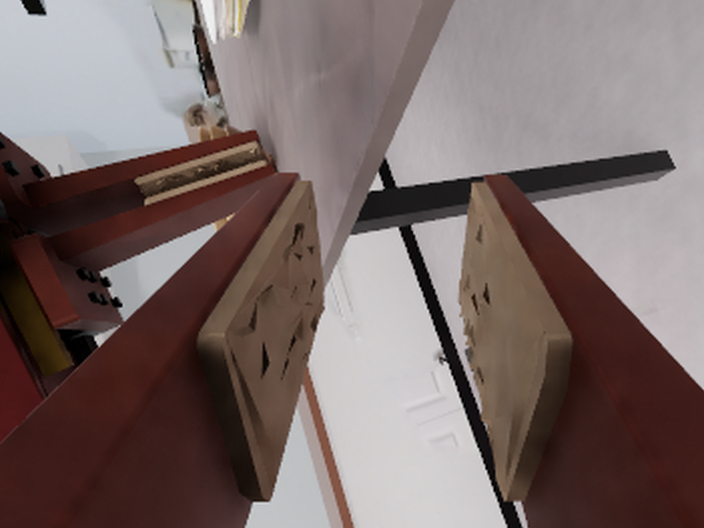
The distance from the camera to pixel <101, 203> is 144 mm.
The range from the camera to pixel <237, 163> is 152 mm.
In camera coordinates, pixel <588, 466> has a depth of 26 mm.
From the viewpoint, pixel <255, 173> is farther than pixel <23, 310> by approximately 24 mm.
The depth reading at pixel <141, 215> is 135 mm.
